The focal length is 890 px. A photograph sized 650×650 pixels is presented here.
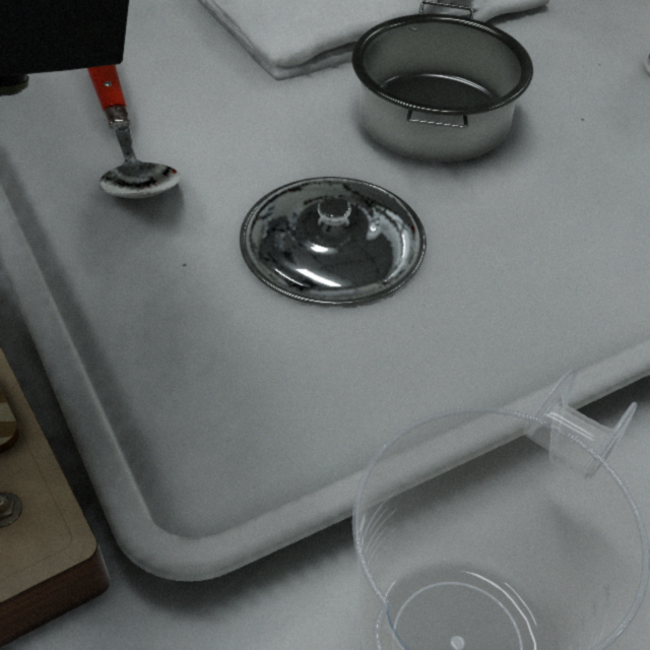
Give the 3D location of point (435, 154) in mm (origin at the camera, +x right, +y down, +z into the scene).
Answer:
(60, -93, 484)

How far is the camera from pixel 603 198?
474 millimetres

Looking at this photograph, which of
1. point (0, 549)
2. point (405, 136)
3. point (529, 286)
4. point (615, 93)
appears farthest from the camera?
point (615, 93)

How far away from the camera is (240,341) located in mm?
401

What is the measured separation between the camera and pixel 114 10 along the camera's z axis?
0.203 meters

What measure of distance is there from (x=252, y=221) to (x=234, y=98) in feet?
0.387

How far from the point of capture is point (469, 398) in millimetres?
384

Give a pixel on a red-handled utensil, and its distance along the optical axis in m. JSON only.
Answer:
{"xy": [145, 176], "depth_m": 0.474}

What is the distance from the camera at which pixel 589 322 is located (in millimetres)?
415

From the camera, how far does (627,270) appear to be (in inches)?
17.25

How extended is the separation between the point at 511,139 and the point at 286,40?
150mm

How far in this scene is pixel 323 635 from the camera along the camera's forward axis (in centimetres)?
31.6

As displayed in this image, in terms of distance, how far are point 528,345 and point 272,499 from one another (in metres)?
0.139

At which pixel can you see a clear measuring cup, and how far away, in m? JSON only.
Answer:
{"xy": [505, 572], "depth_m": 0.329}

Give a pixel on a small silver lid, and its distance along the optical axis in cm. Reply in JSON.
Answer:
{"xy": [360, 218], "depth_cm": 44.0}

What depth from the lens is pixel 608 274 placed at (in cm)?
43.6

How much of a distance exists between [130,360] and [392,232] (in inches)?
5.57

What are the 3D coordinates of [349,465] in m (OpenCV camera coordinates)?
(0.010, 0.057, 0.360)

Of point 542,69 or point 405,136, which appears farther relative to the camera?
point 542,69

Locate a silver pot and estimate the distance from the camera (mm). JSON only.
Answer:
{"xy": [476, 68], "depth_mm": 532}

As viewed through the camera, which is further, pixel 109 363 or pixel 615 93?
pixel 615 93
